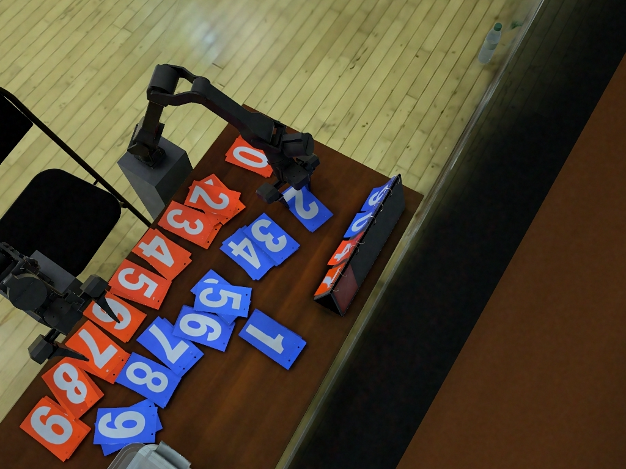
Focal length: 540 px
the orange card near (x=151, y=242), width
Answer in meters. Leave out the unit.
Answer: 0.08
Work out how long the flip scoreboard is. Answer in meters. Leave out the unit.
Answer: 0.39
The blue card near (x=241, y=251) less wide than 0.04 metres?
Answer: No
